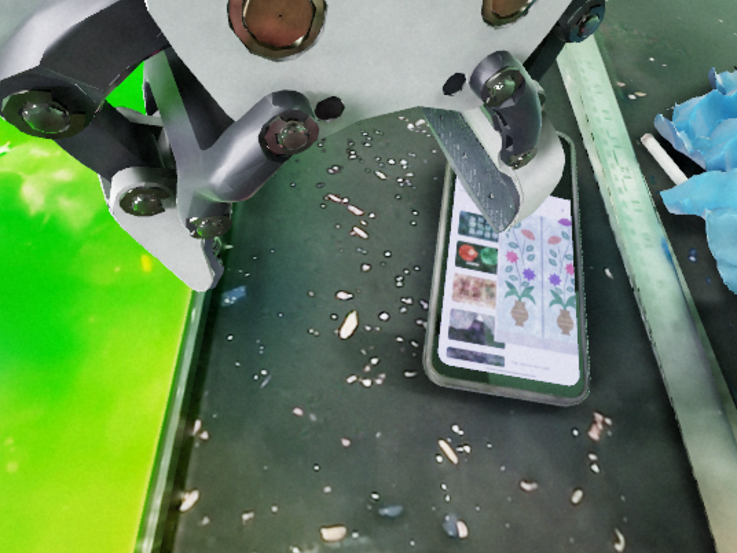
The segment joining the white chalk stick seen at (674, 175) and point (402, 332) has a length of 21.2 cm.
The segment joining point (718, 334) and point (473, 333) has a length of 14.7 cm.
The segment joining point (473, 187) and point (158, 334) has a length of 13.6 cm.
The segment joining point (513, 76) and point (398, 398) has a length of 13.8 cm.
